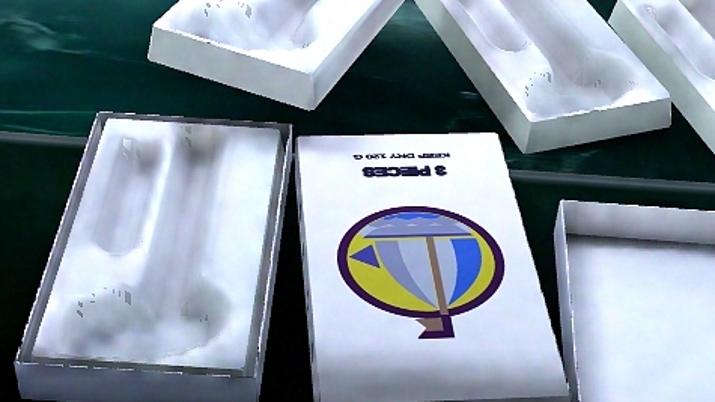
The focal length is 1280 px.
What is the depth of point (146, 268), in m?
0.618
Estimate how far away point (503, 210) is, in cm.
65.0
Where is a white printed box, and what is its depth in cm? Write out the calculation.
Pixel: (408, 274)
Edges: (305, 297), (538, 277)
Apparent size = √((538 - 305)² + (297 - 277)²) = 234 px
Physical size ≈ 11.2 cm
Depth = focal length · physical size / apparent size = 1280 · 11.2 / 234 = 61.3 cm
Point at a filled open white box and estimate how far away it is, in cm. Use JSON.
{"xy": [41, 378], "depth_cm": 56.6}
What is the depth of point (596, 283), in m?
0.649
